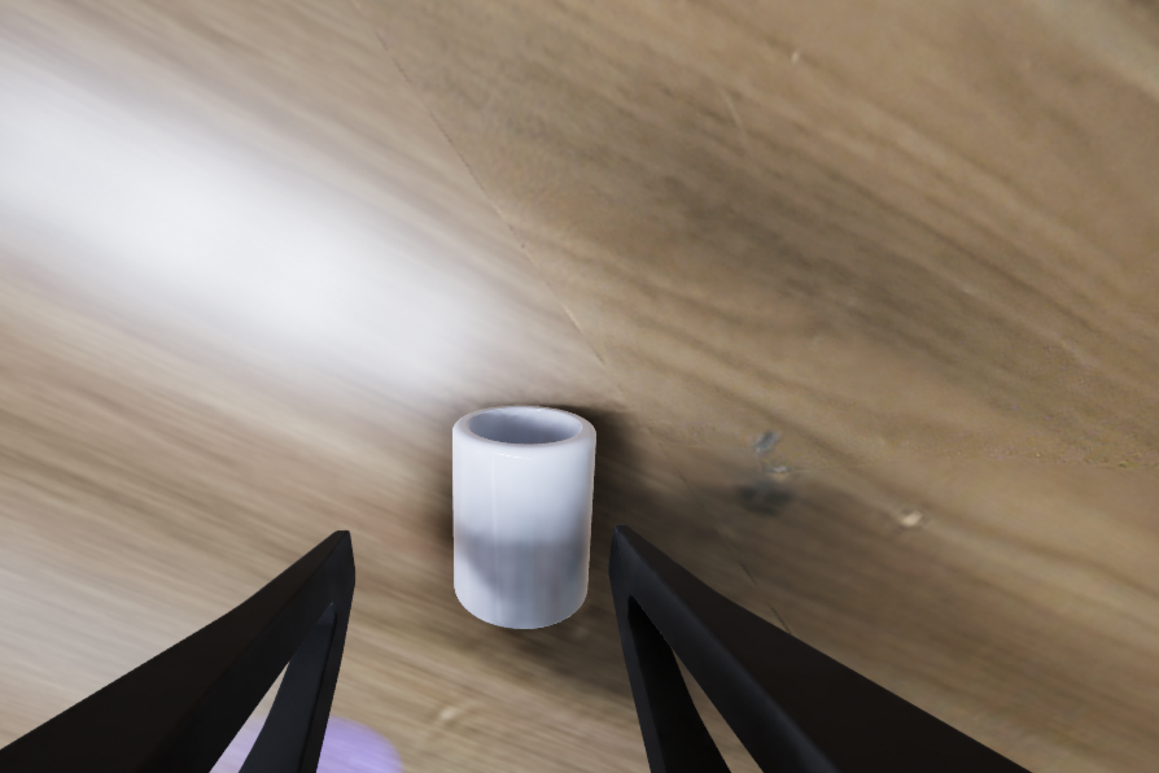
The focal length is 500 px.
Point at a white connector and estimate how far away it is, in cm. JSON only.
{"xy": [499, 490], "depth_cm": 10.4}
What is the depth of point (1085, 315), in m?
0.133
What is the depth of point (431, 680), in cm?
15.2
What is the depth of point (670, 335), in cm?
13.1
